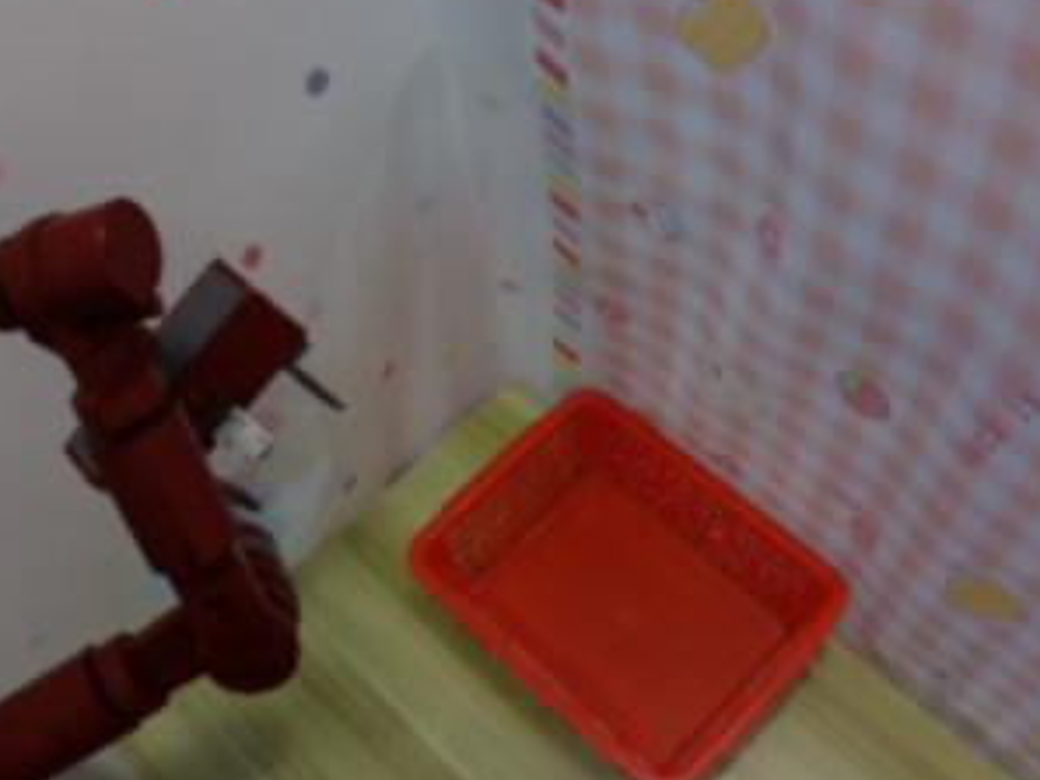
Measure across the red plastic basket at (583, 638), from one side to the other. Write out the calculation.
Physical span ~ 27.3 cm
Edges: (529, 692), (719, 479)
Span in the image = sqrt((719 - 529)**2 + (692 - 479)**2) = 285 px
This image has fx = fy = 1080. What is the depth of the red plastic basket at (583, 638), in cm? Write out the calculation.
Distance = focal length * physical span / span in the image = 1080 * 27.3 / 285 = 103.5 cm
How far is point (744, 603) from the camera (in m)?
1.06
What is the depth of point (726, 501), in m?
1.01
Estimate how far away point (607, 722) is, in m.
1.01
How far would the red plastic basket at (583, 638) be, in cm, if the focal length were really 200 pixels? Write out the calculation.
Distance = focal length * physical span / span in the image = 200 * 27.3 / 285 = 19.2 cm
